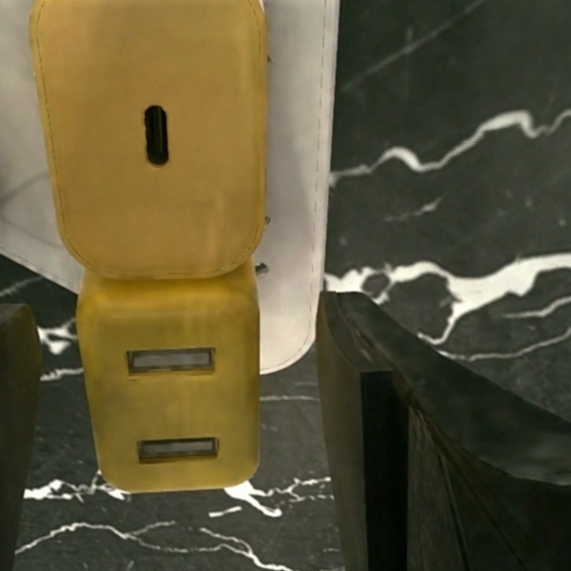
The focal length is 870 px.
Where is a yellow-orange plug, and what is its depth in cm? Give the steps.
Pixel: (189, 98)
Edges: (44, 139), (265, 139)
Span in the image = 265 - 44 = 221 px
True span ≈ 2.8 cm
Depth = focal length · true span / span in the image = 870 · 2.8 / 221 = 11.0 cm
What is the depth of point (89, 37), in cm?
10.1
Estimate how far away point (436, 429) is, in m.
0.087
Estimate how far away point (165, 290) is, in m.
0.121
